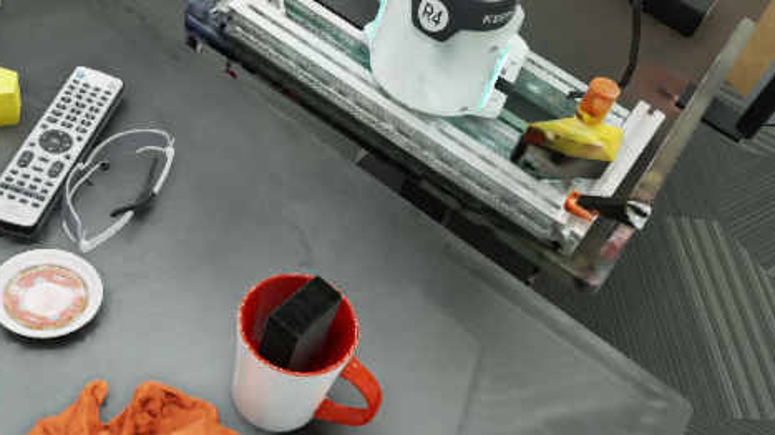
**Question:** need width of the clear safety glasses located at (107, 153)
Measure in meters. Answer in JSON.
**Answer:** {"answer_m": 0.069}

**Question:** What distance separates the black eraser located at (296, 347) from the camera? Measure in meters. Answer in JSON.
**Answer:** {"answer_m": 0.592}

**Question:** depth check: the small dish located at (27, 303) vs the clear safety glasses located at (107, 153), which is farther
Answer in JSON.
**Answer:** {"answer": "clear safety glasses"}

